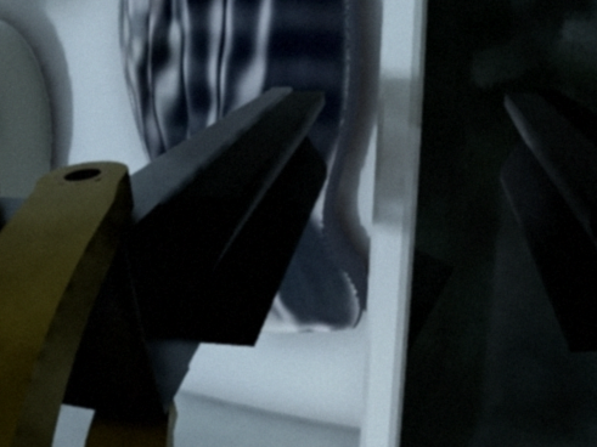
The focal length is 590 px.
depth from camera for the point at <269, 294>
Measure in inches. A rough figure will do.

About 3 inches from the camera.

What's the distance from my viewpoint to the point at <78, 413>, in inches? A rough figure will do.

Looks like 8 inches.

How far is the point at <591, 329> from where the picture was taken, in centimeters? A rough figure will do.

The camera is 6 centimeters from the point at <591, 329>.

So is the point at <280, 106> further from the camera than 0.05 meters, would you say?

Yes.

